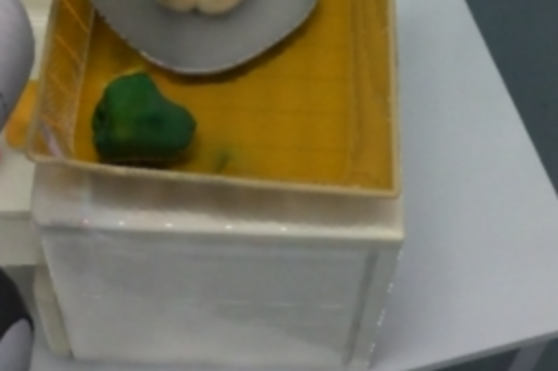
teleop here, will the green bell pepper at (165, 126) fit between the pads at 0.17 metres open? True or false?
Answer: True
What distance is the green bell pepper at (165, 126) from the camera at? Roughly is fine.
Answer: 1.01 metres
